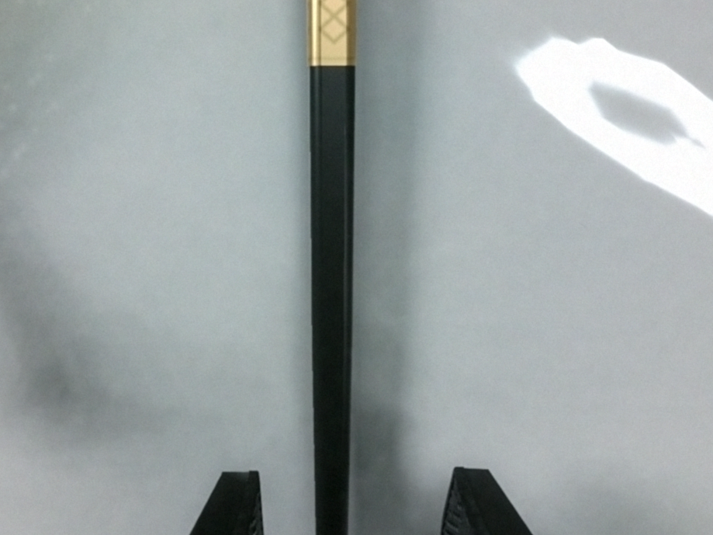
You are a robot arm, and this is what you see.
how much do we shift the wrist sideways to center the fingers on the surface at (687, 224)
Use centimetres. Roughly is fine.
6 centimetres right.
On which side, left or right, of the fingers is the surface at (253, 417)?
Left.
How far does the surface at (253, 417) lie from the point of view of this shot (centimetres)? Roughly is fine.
Roughly 12 centimetres.
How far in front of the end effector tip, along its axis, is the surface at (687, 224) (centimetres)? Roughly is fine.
Roughly 3 centimetres.
